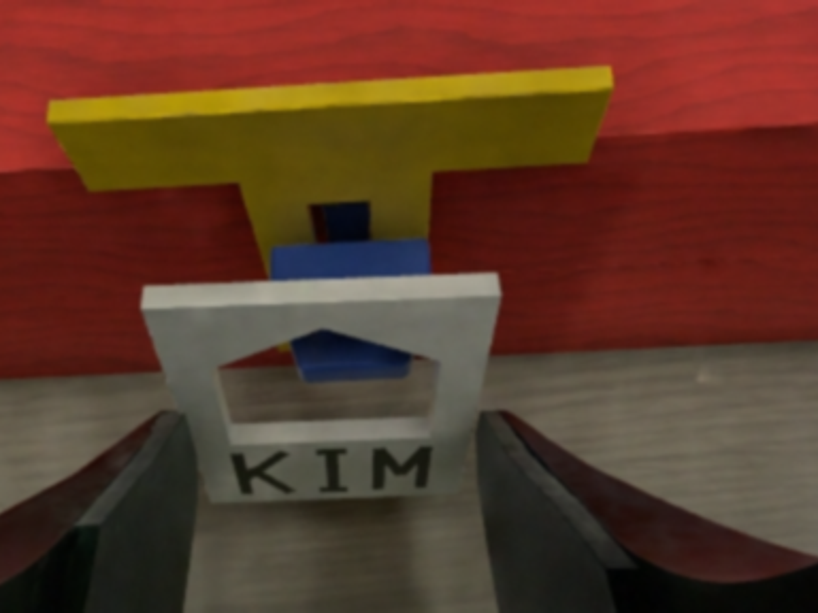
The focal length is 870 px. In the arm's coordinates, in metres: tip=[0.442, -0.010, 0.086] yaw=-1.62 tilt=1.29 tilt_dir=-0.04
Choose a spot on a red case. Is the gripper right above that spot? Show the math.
Red case: at (473, 120)
Going straight down, the gripper lands at: (347, 481)
Gap right in the image ≈ 0.023 m
Gap up in the image ≈ 0.021 m
Image right, in the arm's axes = (cos(yaw), sin(yaw)) = (cos(-1.62), sin(-1.62)) = (-0.049, -0.999)
Image up, in the arm's axes = (-sin(yaw), cos(yaw)) = (0.999, -0.049)
Move = gap right · image right + gap up · image up = 0.023 · (-0.049, -0.999) + 0.021 · (0.999, -0.049) = (0.020, -0.024) m
New position = tip + move = (0.442, -0.010) + (0.020, -0.024) = (0.462, -0.034) m
Length of the move = √(0.020² + (-0.024)²) = 0.031 m
Lined up (within 0.02 m)? 0.031 ≥ 0.02, so no
